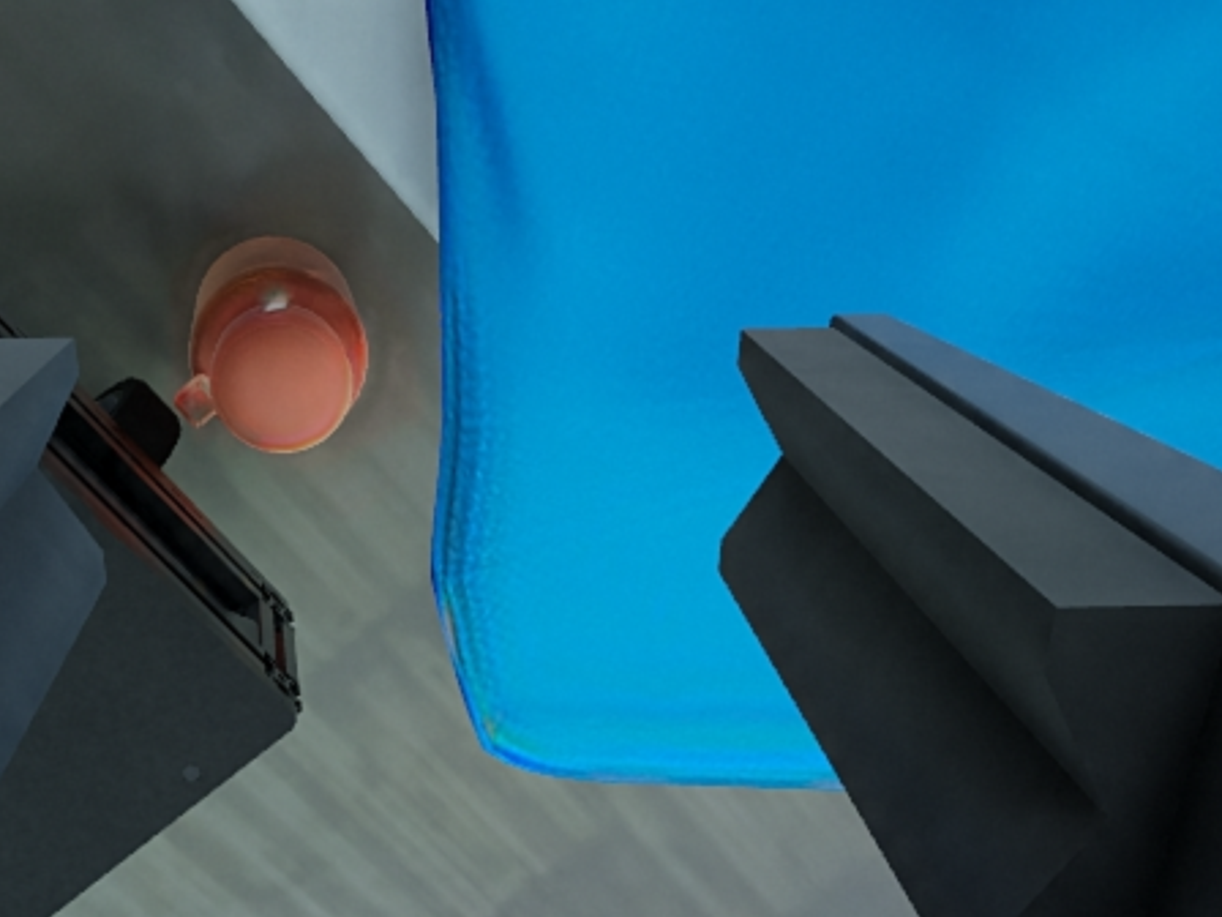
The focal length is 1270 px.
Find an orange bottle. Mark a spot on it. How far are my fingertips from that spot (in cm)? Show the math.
Where the fingertips would meet: pixel (411, 446), depth ≈ 11.0 cm
Orange bottle: pixel (298, 309), depth ≈ 77.7 cm
Ahead = object depth − fingertip depth = 77.7 − 11.0 = 66.7 cm
Right of the fingertips ≈ -8.5 cm
Down from the fingertips ≈ -19.0 cm
Total distance = √(ahead² + right² + down²) = √(66.7² + (-8.5)² + (-19.0)²) = 69.9 cm
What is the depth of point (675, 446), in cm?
23.5
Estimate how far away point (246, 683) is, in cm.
61.5
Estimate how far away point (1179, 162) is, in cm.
21.2
